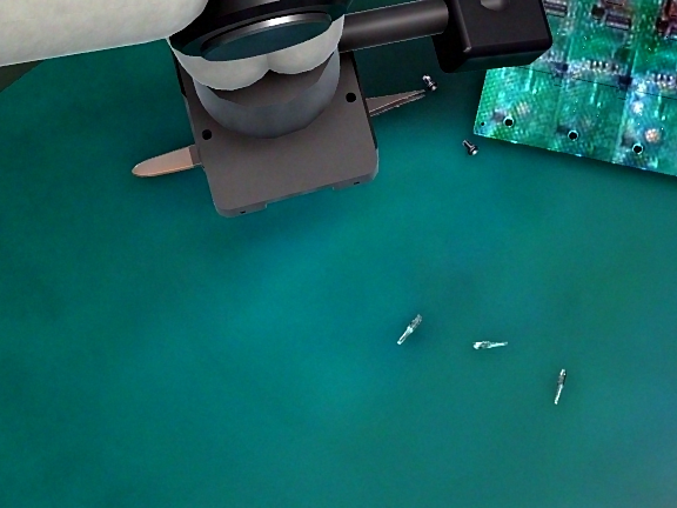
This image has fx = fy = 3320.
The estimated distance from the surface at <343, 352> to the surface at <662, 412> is 0.13m.
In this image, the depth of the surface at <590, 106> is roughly 1.39m.
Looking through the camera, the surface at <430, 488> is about 1.36m away.
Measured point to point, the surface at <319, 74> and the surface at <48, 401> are 0.23m apart.
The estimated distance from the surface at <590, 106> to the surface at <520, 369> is 0.12m.
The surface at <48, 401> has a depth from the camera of 1.38m.
